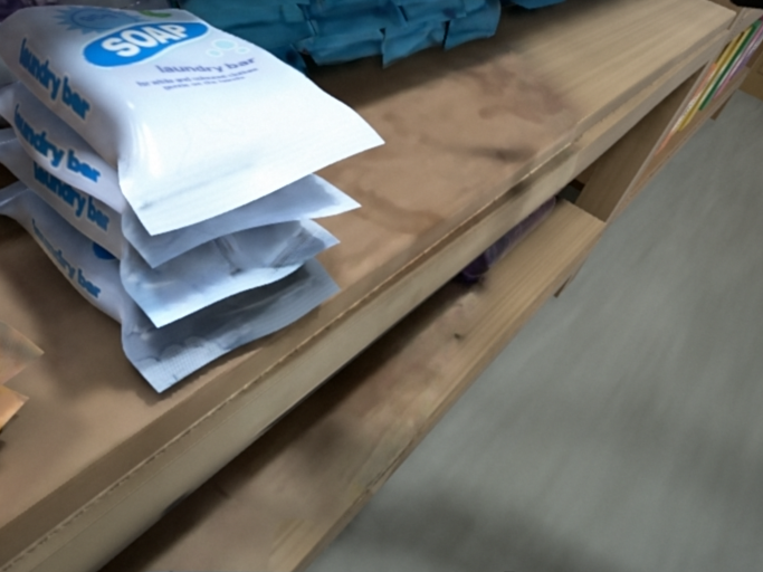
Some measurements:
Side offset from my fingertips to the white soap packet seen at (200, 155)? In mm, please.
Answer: left by 40 mm
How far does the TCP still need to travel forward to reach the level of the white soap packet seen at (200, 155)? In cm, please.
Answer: 3.1 cm
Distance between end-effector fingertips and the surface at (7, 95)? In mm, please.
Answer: 197 mm
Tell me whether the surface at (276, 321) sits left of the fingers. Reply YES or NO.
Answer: YES
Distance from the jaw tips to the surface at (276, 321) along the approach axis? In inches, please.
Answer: 3.7 in
